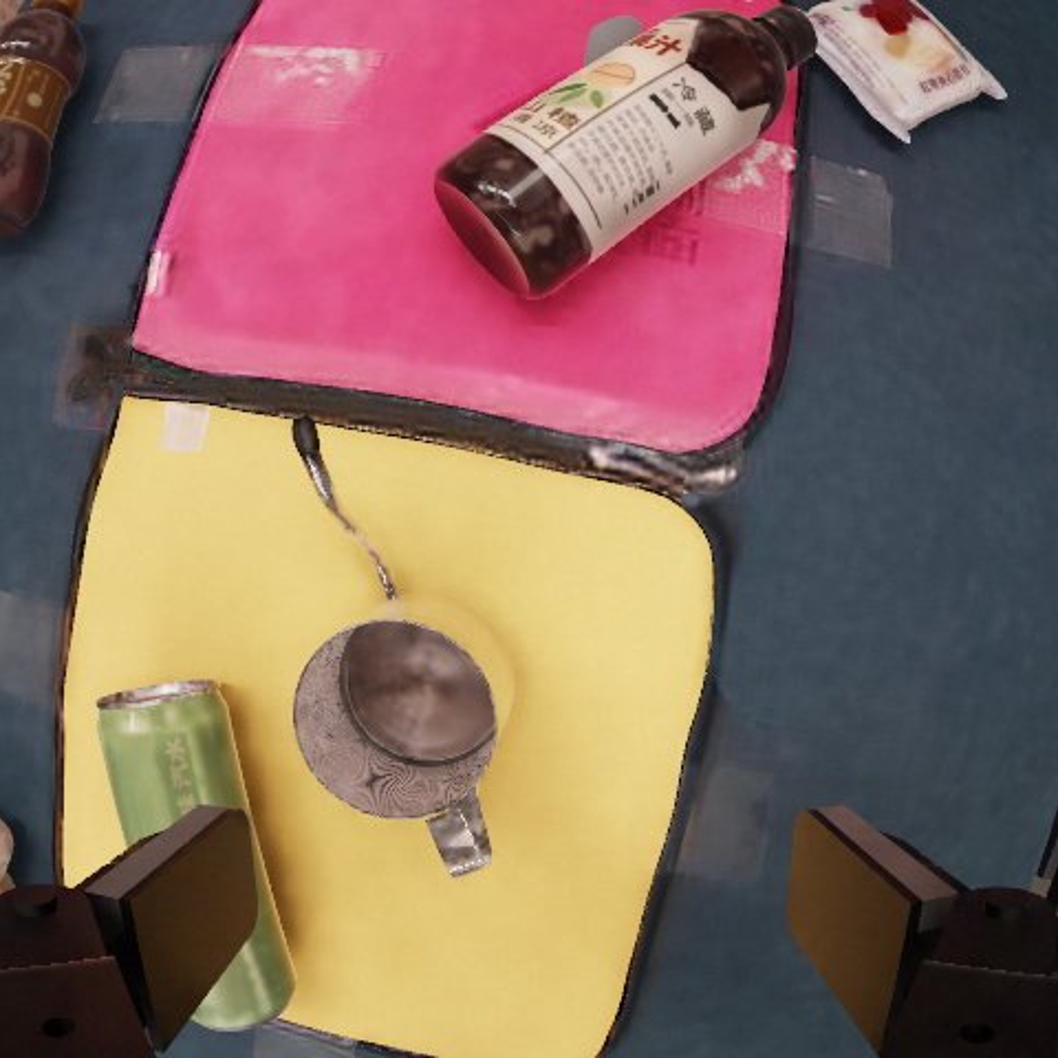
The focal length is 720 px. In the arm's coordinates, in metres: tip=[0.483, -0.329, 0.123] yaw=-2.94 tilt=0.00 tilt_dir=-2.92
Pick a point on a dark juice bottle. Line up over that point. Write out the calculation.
Dark juice bottle: at (534, 239)
Where the gripper would land: (523, 676)
Error right in the picture ≈ 0.004 m
Error up in the picture ≈ 0.158 m
Picture right, in the arm's axes = (cos(yaw), sin(yaw)) = (cos(-2.94), sin(-2.94)) = (-0.980, -0.200)
Picture up, in the arm's axes = (-sin(yaw), cos(yaw)) = (0.200, -0.980)
Move = error right × picture right + error up × picture up = 0.004 × (-0.980, -0.200) + 0.158 × (0.200, -0.980) = (0.028, -0.156) m
Goal = tip + move = (0.483, -0.329) + (0.028, -0.156) = (0.511, -0.485) m
Length of the move = √(0.028² + (-0.156)²) = 0.158 m
Lined up before the move (within 0.02 m)? 0.158 ≥ 0.02, so no
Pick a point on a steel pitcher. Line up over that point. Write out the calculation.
Steel pitcher: at (358, 726)
Where the gripper would land: (523, 676)
Error right in the picture ≈ -0.069 m
Error up in the picture ≈ -0.022 m
Picture right, in the arm's axes = (cos(yaw), sin(yaw)) = (cos(-2.94), sin(-2.94)) = (-0.980, -0.200)
Picture up, in the arm's axes = (-sin(yaw), cos(yaw)) = (0.200, -0.980)
Move = error right × picture right + error up × picture up = -0.069 × (-0.980, -0.200) + (-0.022) × (0.200, -0.980) = (0.063, 0.035) m
Goal = tip + move = (0.483, -0.329) + (0.063, 0.035) = (0.546, -0.294) m
Length of the move = √(0.063² + 0.035²) = 0.072 m
Lined up before the move (within 0.02 m)? 0.072 ≥ 0.02, so no
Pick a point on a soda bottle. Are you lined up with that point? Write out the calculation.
Soda bottle: at (14, 144)
Where the gripper would land: (523, 676)
Error right in the picture ≈ -0.247 m
Error up in the picture ≈ 0.248 m
Picture right, in the arm's axes = (cos(yaw), sin(yaw)) = (cos(-2.94), sin(-2.94)) = (-0.980, -0.200)
Picture up, in the arm's axes = (-sin(yaw), cos(yaw)) = (0.200, -0.980)
Move = error right × picture right + error up × picture up = -0.247 × (-0.980, -0.200) + 0.248 × (0.200, -0.980) = (0.292, -0.194) m
Goal = tip + move = (0.483, -0.329) + (0.292, -0.194) = (0.775, -0.523) m
Length of the move = √(0.292² + (-0.194)²) = 0.351 m
Lined up (within 0.02 m)? 0.351 ≥ 0.02, so no
